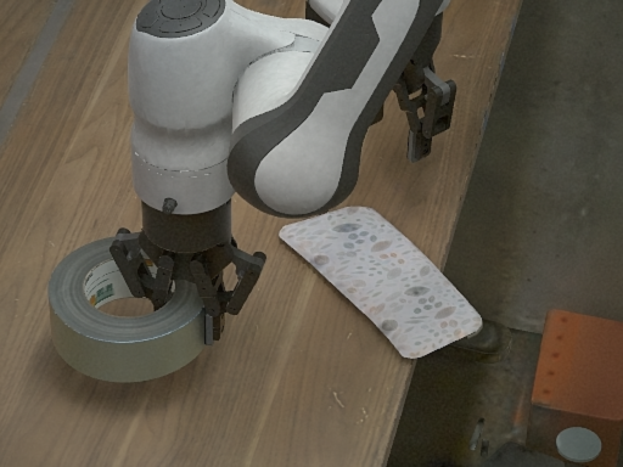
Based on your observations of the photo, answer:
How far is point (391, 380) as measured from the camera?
2035 mm

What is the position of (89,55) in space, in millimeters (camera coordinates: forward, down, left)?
(2395, -187, 233)

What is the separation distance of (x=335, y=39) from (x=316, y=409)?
0.447 m

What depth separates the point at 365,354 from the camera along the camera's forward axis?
205.9cm

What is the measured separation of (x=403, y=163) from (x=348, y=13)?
24.25 inches

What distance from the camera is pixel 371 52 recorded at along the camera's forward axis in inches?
65.90

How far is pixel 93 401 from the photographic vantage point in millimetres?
2005

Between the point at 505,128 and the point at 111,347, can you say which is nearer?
the point at 111,347

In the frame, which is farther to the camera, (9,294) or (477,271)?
(477,271)

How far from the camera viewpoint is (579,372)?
315.1 cm

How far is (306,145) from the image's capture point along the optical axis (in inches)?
67.22

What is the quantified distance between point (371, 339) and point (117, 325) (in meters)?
0.259

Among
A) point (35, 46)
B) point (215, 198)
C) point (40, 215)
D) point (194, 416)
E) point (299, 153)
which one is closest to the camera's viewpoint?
point (299, 153)

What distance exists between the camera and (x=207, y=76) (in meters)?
1.768

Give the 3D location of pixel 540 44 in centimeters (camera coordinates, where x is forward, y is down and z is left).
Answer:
(302.6, -25.1, -30.5)

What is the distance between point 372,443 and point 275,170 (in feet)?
1.166

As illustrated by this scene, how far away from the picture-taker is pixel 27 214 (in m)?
2.196

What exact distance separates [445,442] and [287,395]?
1195 millimetres

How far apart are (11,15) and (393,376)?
0.674 m

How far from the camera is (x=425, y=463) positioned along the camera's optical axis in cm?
315.1

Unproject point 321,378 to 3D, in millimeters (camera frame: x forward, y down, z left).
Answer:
(2034, 130, -9)

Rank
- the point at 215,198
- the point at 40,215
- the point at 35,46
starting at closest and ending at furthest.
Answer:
the point at 215,198, the point at 40,215, the point at 35,46

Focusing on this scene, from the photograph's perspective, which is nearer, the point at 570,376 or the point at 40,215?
the point at 40,215
